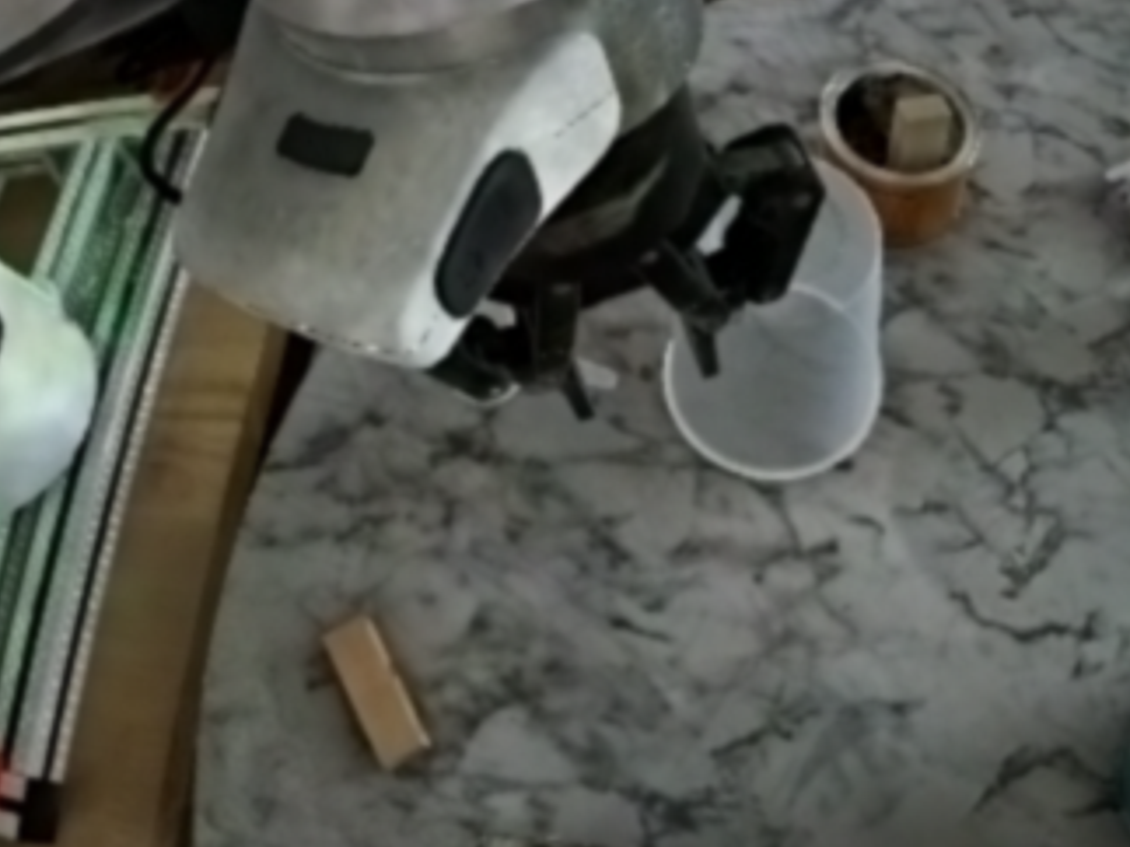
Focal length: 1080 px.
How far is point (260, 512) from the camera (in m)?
0.59
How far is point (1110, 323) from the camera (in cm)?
50.0
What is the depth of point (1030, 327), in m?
0.51
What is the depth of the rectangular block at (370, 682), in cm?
55.8
